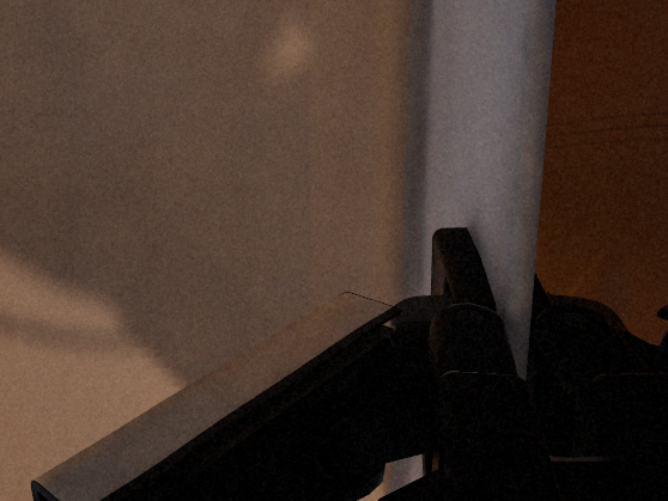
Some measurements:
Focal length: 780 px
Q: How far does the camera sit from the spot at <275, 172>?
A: about 28.3 cm
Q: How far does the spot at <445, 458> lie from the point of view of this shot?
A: about 9.2 cm
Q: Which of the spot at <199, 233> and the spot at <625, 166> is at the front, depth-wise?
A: the spot at <199, 233>
